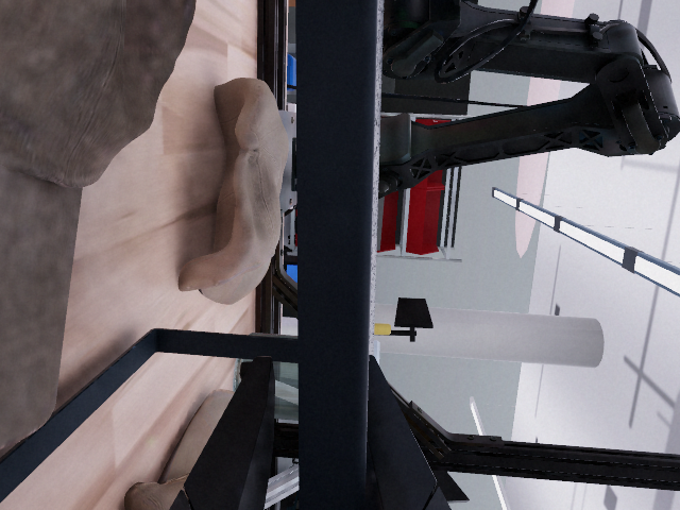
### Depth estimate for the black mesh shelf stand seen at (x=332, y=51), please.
Approximately 0.076m.

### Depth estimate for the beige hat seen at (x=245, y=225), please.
Approximately 0.374m.

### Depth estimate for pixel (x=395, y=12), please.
Approximately 0.432m.

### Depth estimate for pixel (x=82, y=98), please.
Approximately 0.146m.

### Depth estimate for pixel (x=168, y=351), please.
Approximately 0.325m.

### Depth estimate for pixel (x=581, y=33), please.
Approximately 0.447m.

